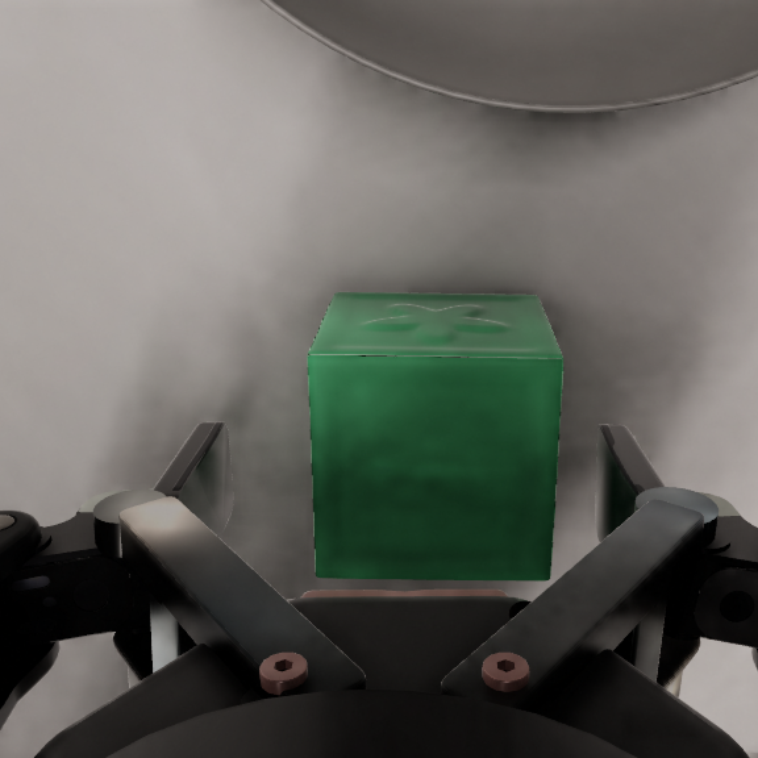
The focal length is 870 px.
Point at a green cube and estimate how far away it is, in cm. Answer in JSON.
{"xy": [454, 475], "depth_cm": 19.2}
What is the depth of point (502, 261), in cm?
23.1
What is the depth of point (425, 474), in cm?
19.2
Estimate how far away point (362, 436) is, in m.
0.189
